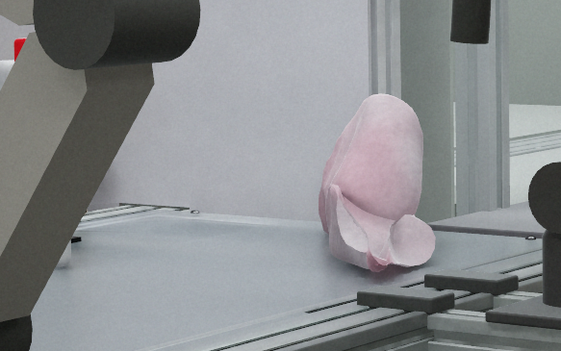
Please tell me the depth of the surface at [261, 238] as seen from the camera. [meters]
1.87 metres
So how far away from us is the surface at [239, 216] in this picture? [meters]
2.02 metres
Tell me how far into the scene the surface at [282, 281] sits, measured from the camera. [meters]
1.63 metres
